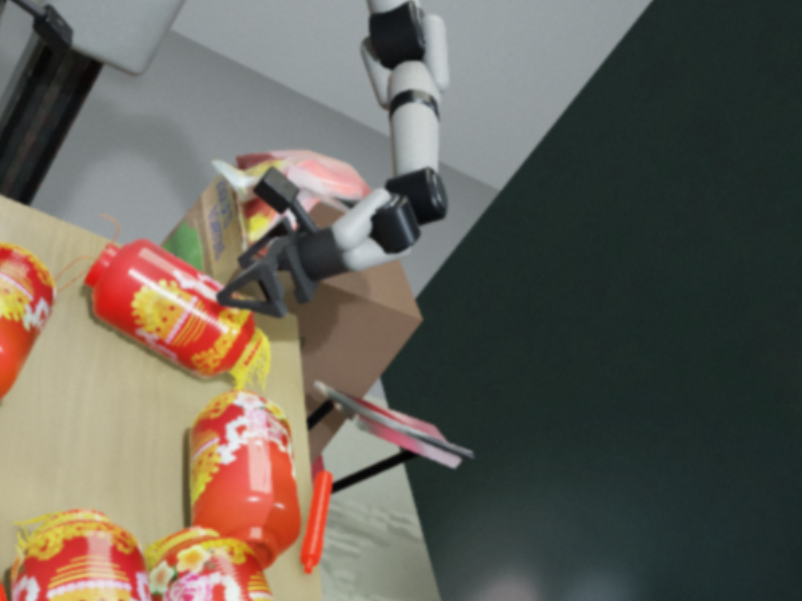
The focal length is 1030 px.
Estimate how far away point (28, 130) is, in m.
1.676
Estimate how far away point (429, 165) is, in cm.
122.5
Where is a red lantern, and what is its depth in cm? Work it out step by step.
Pixel: (138, 303)
Opposite edges: (162, 354), (208, 277)
Apparent size = sqrt((208 - 162)^2 + (354 - 277)^2) = 90 px
Physical size: about 10.4 cm
Distance = focal length * physical size / apparent size = 1030 * 10.4 / 90 = 119.0 cm
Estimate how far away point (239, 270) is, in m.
1.416
